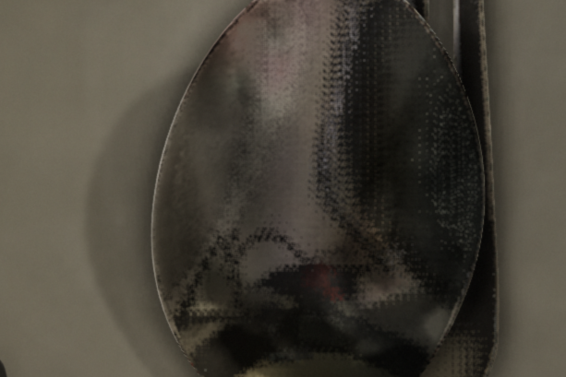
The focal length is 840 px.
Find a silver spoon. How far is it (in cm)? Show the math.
Position in the image: (297, 158)
Endpoints: (191, 364), (445, 50)
Apparent span = sqrt((445 - 191)^2 + (364 - 50)^2) = 404 px
Real span: about 4.7 cm
Distance from the camera = focal length * real span / apparent span = 840 * 4.7 / 404 = 9.8 cm
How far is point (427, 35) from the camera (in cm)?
8.4
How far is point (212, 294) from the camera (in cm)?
10.1
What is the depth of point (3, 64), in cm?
10.0
